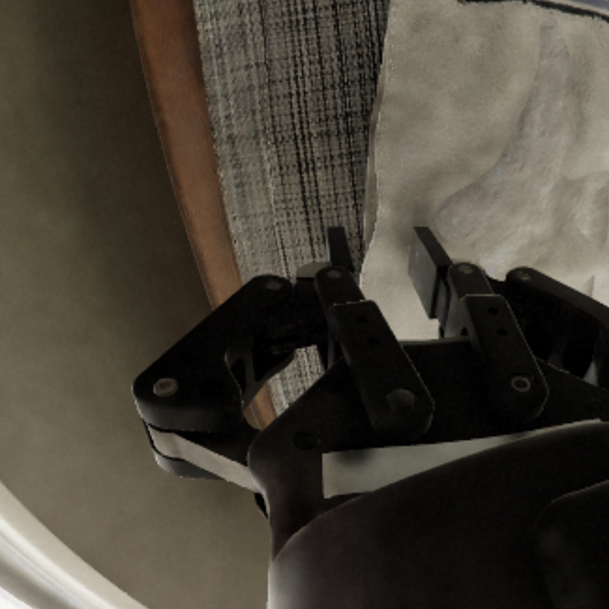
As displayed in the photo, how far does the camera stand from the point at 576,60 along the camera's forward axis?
0.421 feet

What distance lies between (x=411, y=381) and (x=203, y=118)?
13.7cm

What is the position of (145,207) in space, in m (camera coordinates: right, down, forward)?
(-0.122, -0.070, 0.303)

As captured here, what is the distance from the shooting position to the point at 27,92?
0.169m

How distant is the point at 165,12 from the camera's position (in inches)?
5.38

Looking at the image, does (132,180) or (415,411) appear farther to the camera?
(132,180)

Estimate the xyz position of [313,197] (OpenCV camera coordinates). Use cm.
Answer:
(0.4, -4.5, 17.6)

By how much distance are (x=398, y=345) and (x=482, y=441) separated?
0.028 m

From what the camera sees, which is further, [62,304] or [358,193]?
[62,304]

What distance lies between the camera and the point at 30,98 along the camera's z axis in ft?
0.566

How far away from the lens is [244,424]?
89 millimetres

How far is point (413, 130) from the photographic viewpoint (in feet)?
0.494

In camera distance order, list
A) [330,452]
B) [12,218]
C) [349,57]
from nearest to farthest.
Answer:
1. [330,452]
2. [349,57]
3. [12,218]

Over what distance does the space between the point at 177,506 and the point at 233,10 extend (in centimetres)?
32.3

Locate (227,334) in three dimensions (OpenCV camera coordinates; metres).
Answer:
(-0.018, 0.008, 0.102)

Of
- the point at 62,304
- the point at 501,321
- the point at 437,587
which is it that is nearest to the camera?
the point at 437,587

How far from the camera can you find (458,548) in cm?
3.7

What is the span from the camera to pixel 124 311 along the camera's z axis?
0.267m

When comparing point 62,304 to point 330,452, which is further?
point 62,304

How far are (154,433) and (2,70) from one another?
0.189 meters

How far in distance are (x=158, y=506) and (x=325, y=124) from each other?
270mm

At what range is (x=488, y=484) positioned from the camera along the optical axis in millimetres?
41

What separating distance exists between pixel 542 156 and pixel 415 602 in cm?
17.1
